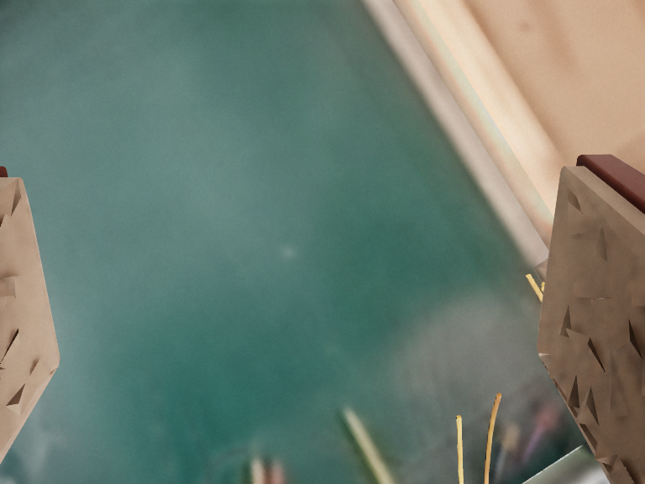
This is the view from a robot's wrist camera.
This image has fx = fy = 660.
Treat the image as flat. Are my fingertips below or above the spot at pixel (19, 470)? above
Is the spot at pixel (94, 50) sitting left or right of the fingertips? left
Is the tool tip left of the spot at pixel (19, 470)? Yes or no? no
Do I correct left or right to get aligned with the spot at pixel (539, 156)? right
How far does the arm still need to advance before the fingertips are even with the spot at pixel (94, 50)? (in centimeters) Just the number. 19.9
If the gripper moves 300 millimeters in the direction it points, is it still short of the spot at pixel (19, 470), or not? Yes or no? no
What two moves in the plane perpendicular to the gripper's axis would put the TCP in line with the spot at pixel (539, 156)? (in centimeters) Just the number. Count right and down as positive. 8.4, 3.8
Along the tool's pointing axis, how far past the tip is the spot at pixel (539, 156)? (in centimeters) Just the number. 16.5
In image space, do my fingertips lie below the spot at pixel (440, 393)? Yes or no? no
